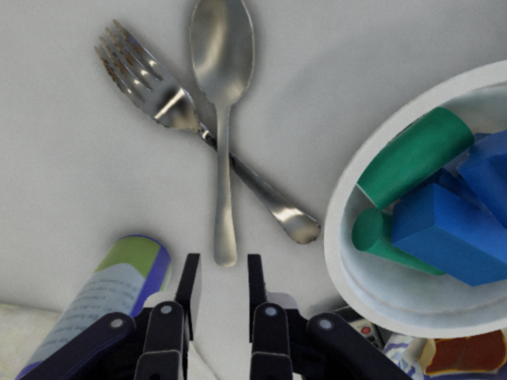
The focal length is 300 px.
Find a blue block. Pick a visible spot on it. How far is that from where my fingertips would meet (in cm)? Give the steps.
Where the fingertips would meet: at (224, 270), depth ≈ 15.6 cm
Blue block: at (463, 231), depth ≈ 15.4 cm
Forward = object depth − fingertip depth = 15.4 − 15.6 = -0.2 cm
Right of the fingertips ≈ 12.2 cm
Down from the fingertips ≈ -2.0 cm
Total distance = √(forward² + right² + down²) = √((-0.2)² + 12.2² + (-2.0)²) = 12.4 cm
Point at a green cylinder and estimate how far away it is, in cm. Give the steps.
Position in the image: (430, 143)
Opposite edges: (398, 136), (428, 177)
Span in the image = √((428 − 398)² + (177 − 136)²) = 51 px
Physical span ≈ 2.9 cm
Depth = focal length × physical span ÷ span in the image = 300 × 2.9 ÷ 51 = 17.1 cm
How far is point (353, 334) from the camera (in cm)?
10.0
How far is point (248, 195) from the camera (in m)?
0.21
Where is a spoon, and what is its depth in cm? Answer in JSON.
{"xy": [225, 71], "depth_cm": 17.6}
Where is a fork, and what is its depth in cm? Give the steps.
Position in the image: (174, 115)
Opposite edges: (140, 110), (173, 77)
Span in the image = √((173 − 140)² + (110 − 77)²) = 47 px
Physical span ≈ 2.7 cm
Depth = focal length × physical span ÷ span in the image = 300 × 2.7 ÷ 47 = 17.2 cm
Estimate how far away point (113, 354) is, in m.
0.10
